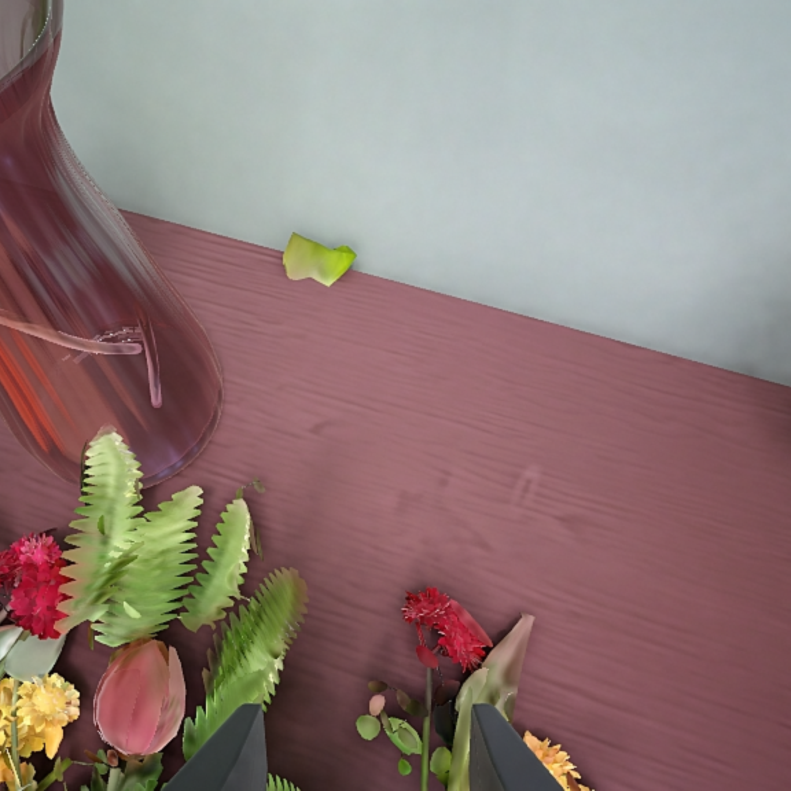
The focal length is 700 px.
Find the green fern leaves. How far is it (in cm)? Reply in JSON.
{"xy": [131, 571], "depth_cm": 30.4}
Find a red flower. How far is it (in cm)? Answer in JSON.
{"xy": [463, 648], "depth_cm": 29.2}
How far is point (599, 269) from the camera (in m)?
0.365
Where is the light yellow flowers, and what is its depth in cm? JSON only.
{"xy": [44, 706], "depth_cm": 27.7}
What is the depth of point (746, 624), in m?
0.312
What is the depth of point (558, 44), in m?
0.273
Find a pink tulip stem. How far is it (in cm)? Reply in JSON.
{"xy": [142, 716], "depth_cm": 26.5}
